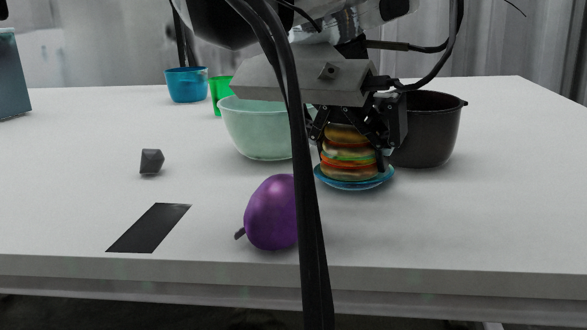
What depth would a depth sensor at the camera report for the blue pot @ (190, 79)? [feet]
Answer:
3.4
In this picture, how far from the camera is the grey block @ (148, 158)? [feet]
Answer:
1.9
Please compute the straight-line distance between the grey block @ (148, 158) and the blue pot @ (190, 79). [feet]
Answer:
1.6
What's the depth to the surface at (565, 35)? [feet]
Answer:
4.8
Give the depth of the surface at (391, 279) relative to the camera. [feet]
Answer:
1.2
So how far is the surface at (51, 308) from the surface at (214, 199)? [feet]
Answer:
4.7
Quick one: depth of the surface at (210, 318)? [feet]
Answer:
4.9
